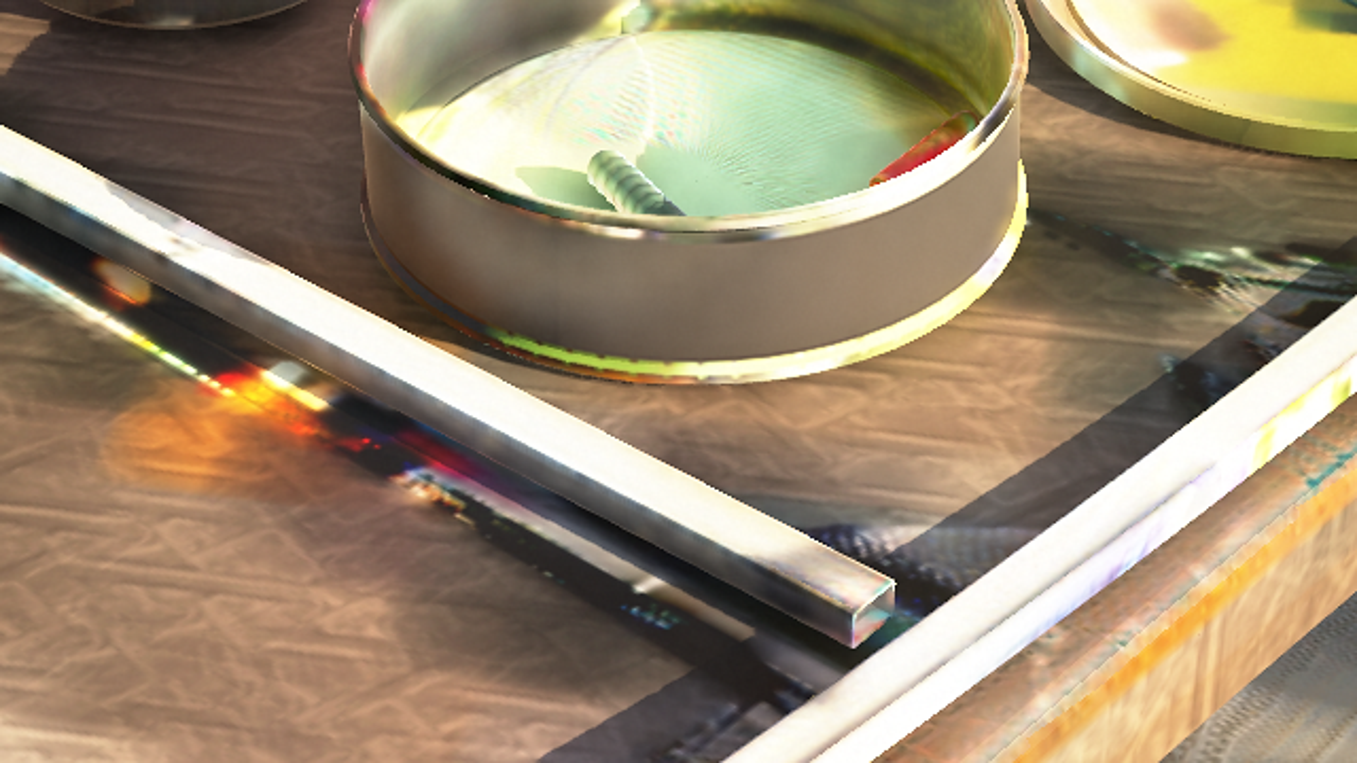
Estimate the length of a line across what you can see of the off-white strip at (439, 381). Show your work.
Physical span ~ 1.4 cm
Edges: (420, 421), (453, 356)
Span in the image = sqrt((453 - 420)**2 + (421 - 356)**2) = 73 px
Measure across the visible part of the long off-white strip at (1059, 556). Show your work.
Physical span ~ 1.4 cm
Edges: (1041, 531), (1089, 597)
Span in the image = sqrt((1089 - 1041)**2 + (597 - 531)**2) = 82 px
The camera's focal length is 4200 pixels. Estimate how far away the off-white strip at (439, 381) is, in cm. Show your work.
Distance = focal length * physical span / span in the image = 4200 * 1.4 / 73 = 80.5 cm
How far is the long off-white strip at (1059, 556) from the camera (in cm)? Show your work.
Distance = focal length * physical span / span in the image = 4200 * 1.4 / 82 = 71.7 cm
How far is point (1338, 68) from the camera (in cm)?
87.2
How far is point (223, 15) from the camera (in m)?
0.888
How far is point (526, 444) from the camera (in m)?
0.762
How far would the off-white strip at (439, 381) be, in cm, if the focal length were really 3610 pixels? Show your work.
Distance = focal length * physical span / span in the image = 3610 * 1.4 / 73 = 69.2 cm
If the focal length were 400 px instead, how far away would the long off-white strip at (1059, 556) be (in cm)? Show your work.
Distance = focal length * physical span / span in the image = 400 * 1.4 / 82 = 6.8 cm
